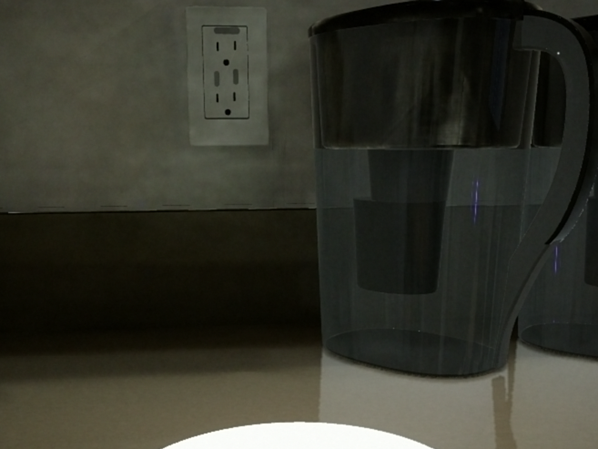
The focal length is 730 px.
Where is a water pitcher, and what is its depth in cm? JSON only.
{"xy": [419, 260], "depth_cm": 51.2}
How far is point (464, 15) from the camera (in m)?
0.465
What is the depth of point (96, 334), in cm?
65.1
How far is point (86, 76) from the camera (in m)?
0.629
